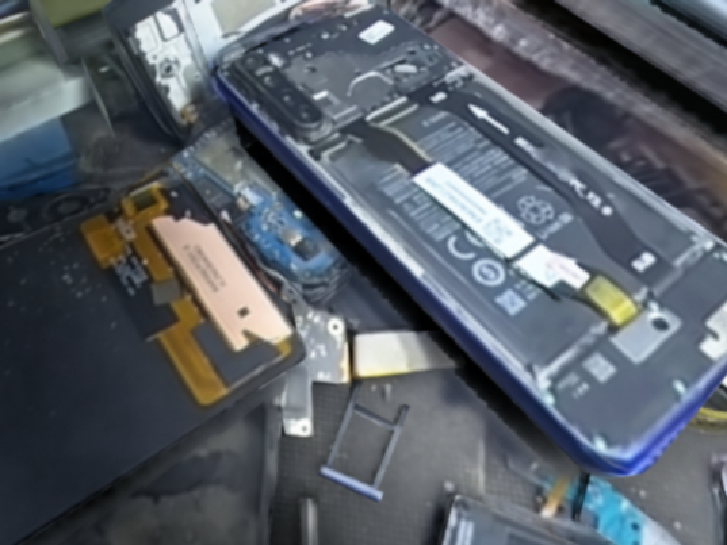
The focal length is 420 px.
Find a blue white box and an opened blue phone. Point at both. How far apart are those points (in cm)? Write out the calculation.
Blue white box: at (2, 165), depth ~ 13.5 cm
Opened blue phone: at (451, 200), depth ~ 11.0 cm
Gap in the image plane ~ 13.6 cm
Depth gap = 13.5 - 11.0 = 2.5 cm
Distance = sqrt(gap in the image plane**2 + depth gap**2) = sqrt(13.6**2 + 2.5**2) = 13.8 cm
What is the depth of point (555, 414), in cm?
8.8
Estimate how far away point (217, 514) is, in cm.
9.3
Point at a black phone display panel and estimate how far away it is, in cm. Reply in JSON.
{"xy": [0, 369], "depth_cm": 9.8}
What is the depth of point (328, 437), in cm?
10.8
